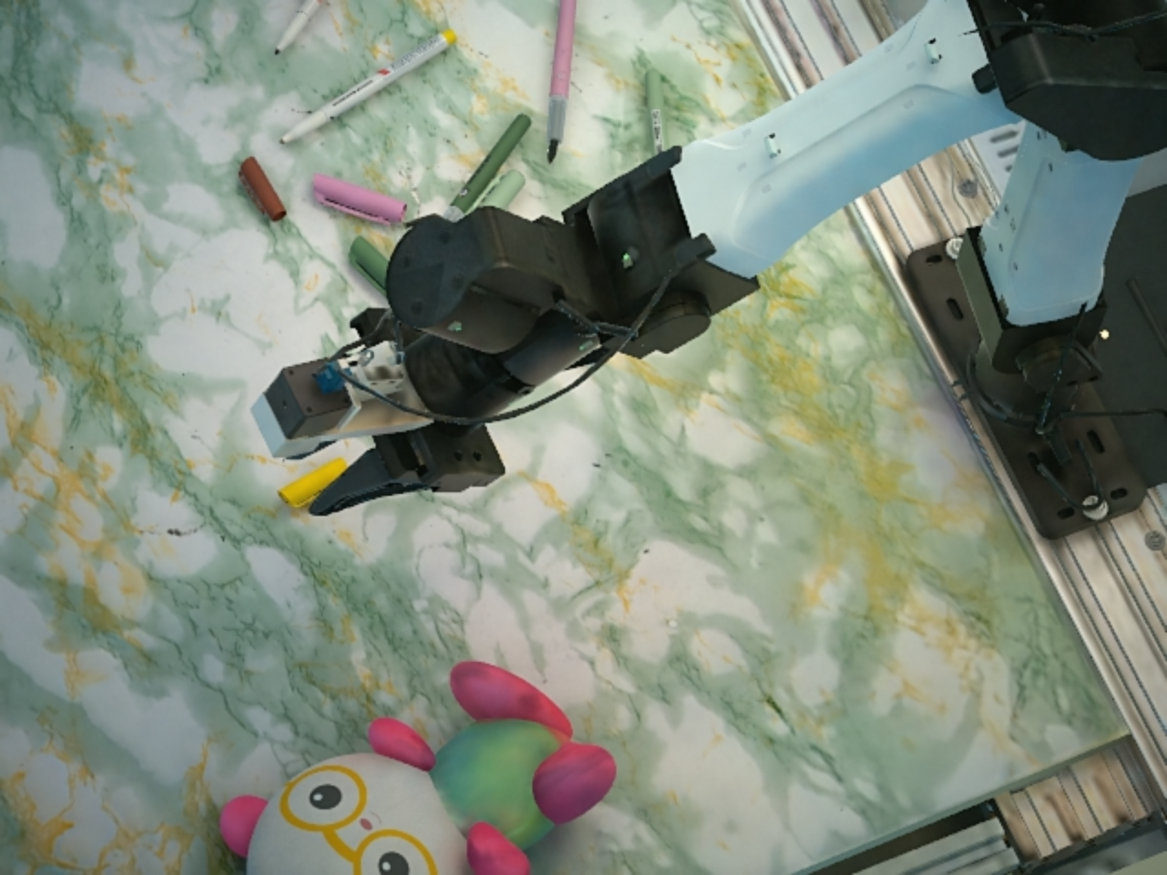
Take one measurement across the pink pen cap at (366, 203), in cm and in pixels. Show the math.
Physical span ≈ 5.8 cm
Edges: (313, 186), (404, 216)
Span in pixels = √((404 − 313)² + (216 − 186)²) = 96 px
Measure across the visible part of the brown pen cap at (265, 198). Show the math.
Physical span ≈ 4.1 cm
Edges: (244, 162), (278, 220)
Span in pixels = √((278 − 244)² + (220 − 162)²) = 67 px
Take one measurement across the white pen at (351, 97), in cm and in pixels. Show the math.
Physical span ≈ 13.2 cm
Edges: (280, 142), (455, 32)
Span in pixels = √((455 − 280)² + (142 − 32)²) = 207 px
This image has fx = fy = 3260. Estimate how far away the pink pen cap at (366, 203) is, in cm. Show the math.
Depth = focal length × physical span ÷ span in pixels = 3260 × 5.8 ÷ 96 = 197.0 cm
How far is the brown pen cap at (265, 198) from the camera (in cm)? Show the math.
Depth = focal length × physical span ÷ span in pixels = 3260 × 4.1 ÷ 67 = 199.5 cm
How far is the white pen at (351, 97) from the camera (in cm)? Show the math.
Depth = focal length × physical span ÷ span in pixels = 3260 × 13.2 ÷ 207 = 207.9 cm
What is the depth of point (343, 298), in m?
1.93
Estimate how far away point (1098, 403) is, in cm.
193.5
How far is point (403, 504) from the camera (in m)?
1.88
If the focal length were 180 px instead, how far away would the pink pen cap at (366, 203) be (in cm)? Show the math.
Depth = focal length × physical span ÷ span in pixels = 180 × 5.8 ÷ 96 = 10.9 cm
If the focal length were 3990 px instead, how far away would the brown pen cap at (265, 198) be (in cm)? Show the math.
Depth = focal length × physical span ÷ span in pixels = 3990 × 4.1 ÷ 67 = 244.2 cm
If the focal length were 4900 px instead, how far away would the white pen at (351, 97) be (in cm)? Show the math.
Depth = focal length × physical span ÷ span in pixels = 4900 × 13.2 ÷ 207 = 312.5 cm
